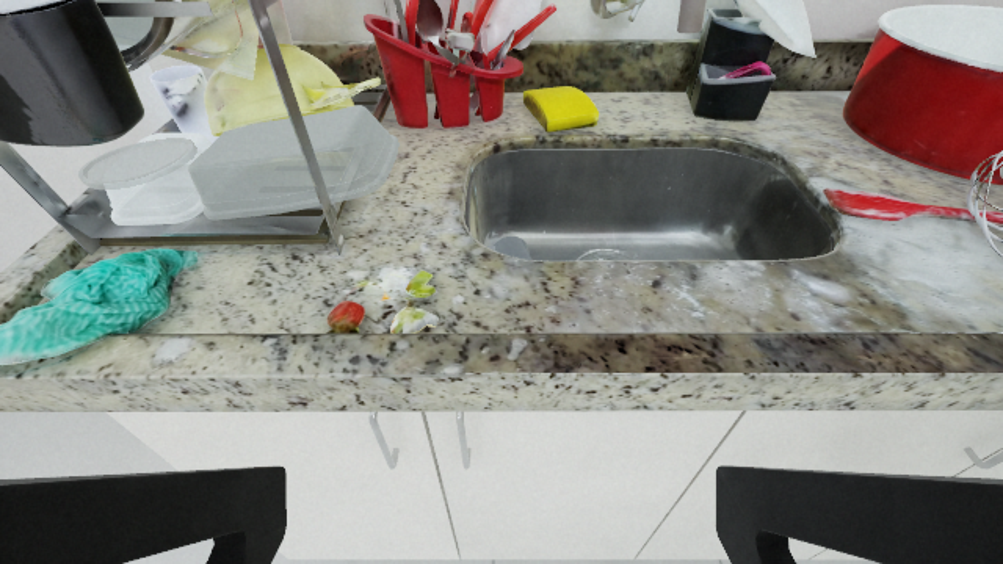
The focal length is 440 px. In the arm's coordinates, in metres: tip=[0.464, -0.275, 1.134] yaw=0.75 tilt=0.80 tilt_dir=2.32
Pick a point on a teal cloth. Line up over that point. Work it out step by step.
Teal cloth: pixel (74, 301)
Going straight down, the gripper lands: below the image
Error right in the image ≈ -0.346 m
Error up in the image ≈ 0.211 m
Image right, in the arm's axes = (cos(yaw), sin(yaw)) = (cos(0.75), sin(0.75)) = (0.732, 0.682)
Image up, in the arm's axes = (-sin(yaw), cos(yaw)) = (-0.682, 0.732)
Move = error right × image right + error up × image up = -0.346 × (0.732, 0.682) + 0.211 × (-0.682, 0.732) = (-0.397, -0.082) m
New position = tip + move = (0.464, -0.275) + (-0.397, -0.082) = (0.067, -0.357) m
Length of the move = √((-0.397)² + (-0.082)²) = 0.405 m
Lined up before moving (within 0.02 m)? 0.405 ≥ 0.02, so no
